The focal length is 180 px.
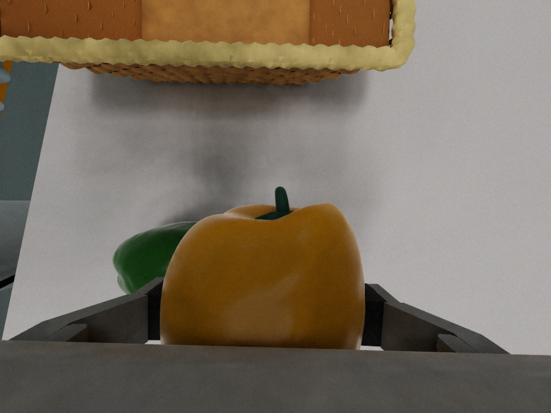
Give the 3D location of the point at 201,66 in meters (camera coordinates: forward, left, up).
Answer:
(0.157, 0.065, 0.124)

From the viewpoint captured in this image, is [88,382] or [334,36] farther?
[334,36]

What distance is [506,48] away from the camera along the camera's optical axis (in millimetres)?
226

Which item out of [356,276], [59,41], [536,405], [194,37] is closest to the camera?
[536,405]

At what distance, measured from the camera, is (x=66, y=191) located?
0.225 m

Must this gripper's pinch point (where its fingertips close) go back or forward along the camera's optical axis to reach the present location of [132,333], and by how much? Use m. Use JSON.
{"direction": "back", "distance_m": 0.024}

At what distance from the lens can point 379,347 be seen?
23.4cm

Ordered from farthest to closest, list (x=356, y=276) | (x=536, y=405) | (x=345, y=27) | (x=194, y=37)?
(x=194, y=37) → (x=345, y=27) → (x=356, y=276) → (x=536, y=405)

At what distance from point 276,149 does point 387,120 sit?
14.7cm

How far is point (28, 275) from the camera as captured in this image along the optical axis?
22.7 cm

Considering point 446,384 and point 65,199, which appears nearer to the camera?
point 446,384

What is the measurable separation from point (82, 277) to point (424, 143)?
47.1cm

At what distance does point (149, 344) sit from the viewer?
1.38 inches

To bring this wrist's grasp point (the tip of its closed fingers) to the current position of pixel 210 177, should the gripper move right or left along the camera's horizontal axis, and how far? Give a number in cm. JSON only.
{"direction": "left", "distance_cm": 7.9}

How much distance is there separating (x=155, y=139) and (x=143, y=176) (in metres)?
0.049

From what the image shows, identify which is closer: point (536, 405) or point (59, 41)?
point (536, 405)

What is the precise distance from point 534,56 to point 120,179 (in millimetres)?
548

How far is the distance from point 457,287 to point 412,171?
0.164m

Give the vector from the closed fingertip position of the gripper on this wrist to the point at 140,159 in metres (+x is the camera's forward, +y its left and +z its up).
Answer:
(0.139, 0.167, 0.101)

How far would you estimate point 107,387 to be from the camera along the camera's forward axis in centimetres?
2.6

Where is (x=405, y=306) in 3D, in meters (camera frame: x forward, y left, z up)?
(0.064, -0.047, -0.036)

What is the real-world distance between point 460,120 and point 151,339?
364mm

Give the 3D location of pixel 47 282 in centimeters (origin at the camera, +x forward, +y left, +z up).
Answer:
(22.8, 29.2, -9.7)

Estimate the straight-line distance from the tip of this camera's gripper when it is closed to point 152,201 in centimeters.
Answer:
21.3

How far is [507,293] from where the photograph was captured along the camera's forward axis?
23.4cm

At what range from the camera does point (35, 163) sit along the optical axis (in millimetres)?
959

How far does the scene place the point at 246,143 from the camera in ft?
0.740
